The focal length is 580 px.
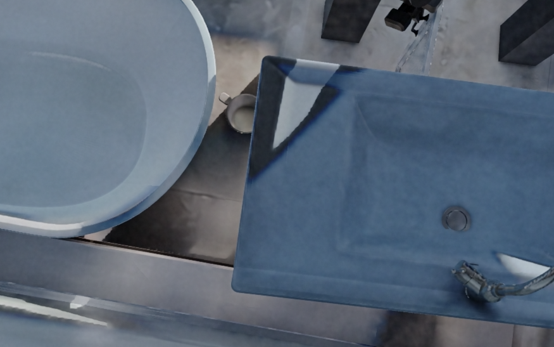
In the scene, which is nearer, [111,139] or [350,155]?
[350,155]

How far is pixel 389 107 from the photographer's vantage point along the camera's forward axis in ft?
4.30

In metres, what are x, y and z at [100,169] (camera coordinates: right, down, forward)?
(-0.572, -0.012, 1.890)

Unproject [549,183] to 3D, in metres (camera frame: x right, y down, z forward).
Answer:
(0.652, 0.024, 1.396)

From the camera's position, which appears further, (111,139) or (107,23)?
(111,139)

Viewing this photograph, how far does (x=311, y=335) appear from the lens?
154.0 cm

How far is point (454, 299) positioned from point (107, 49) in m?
1.28

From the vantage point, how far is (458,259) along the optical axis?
1289mm

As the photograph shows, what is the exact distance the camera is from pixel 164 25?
154.7cm

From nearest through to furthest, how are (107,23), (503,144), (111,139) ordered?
(503,144)
(107,23)
(111,139)

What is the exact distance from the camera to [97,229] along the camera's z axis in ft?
4.50

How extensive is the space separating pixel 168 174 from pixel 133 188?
27.3cm

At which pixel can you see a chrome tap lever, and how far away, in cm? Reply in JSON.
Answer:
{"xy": [466, 269], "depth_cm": 116.7}

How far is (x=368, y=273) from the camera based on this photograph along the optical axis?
1.23 metres

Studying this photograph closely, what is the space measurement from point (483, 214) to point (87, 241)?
1.22 m

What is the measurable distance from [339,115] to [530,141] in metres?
0.47

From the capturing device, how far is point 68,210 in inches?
66.77

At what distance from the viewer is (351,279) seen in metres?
1.23
